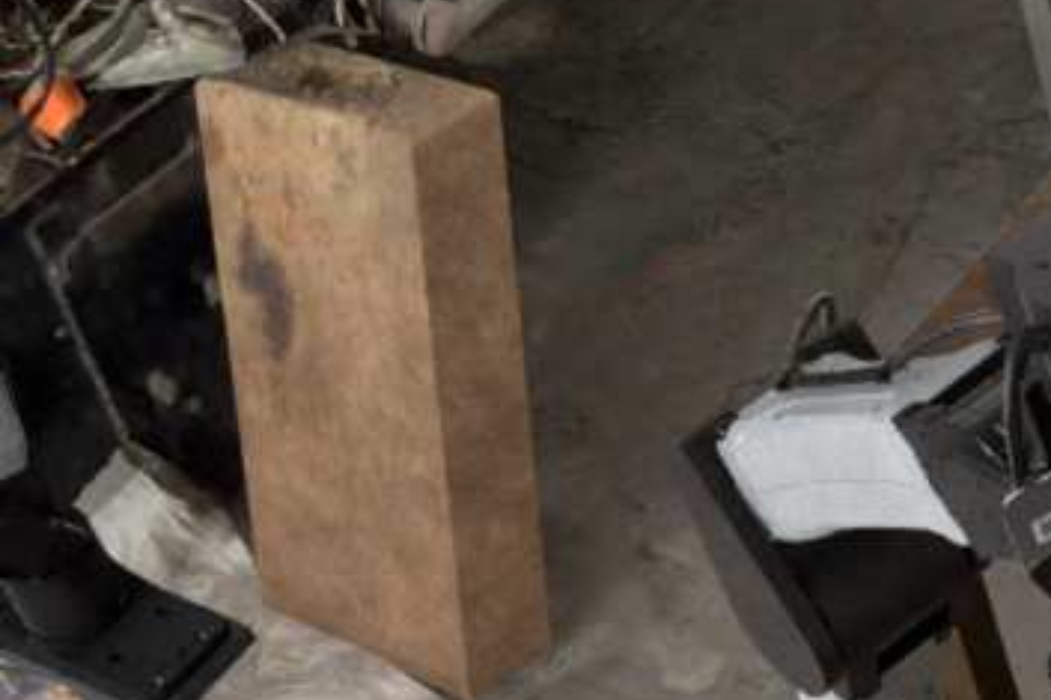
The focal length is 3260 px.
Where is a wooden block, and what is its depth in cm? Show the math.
Position in the image: (340, 430)
Edges: (341, 51), (419, 679)
Apparent size = √((419 − 341)² + (679 − 51)²) = 633 px
Actual size ≈ 48.8 cm
Depth = focal length × actual size ÷ apparent size = 3260 × 48.8 ÷ 633 = 251.3 cm
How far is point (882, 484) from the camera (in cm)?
116.4
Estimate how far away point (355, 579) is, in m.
2.57
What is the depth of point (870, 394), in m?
1.16
